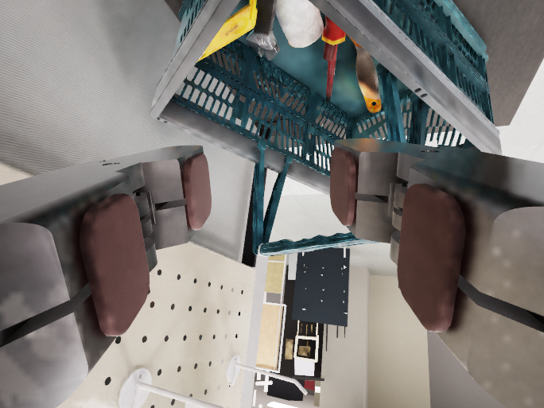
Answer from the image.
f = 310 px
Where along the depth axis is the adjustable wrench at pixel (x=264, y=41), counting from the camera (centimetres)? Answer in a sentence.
The adjustable wrench at pixel (x=264, y=41) lies at roughly 34.8 cm from the camera.

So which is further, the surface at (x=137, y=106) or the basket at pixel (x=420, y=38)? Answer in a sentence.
Of the surface at (x=137, y=106) and the basket at pixel (x=420, y=38), the camera is farther from the surface at (x=137, y=106).

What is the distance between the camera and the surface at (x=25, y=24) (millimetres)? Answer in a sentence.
The range from the camera to the surface at (x=25, y=24) is 218 mm.

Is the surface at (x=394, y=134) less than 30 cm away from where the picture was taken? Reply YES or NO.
YES

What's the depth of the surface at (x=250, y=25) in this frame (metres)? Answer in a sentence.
Seen from the camera, the surface at (x=250, y=25) lies at a depth of 0.314 m.

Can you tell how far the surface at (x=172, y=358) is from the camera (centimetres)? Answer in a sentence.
The camera is separated from the surface at (x=172, y=358) by 29.9 cm.

